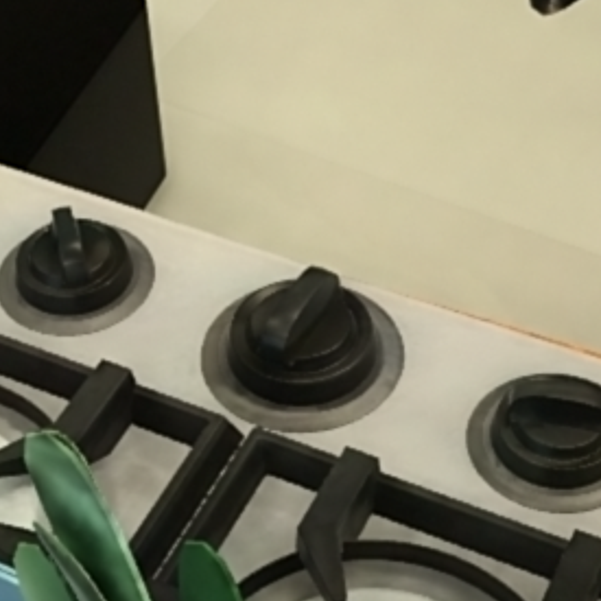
Of the surface at (418, 558) and the surface at (346, 46), which sits deeper in the scene?
1: the surface at (418, 558)
2: the surface at (346, 46)
-> 2
Distance of the surface at (346, 46) relative to the surface at (567, 202)?
1: 6.6 centimeters
2: 29.1 centimeters
3: 13.9 centimeters
-> 2
How far off is the surface at (567, 202) from whoever took this picture?
1: 62.5 centimeters
2: 13.1 centimeters
3: 28.6 centimeters
4: 136.8 centimeters
-> 4
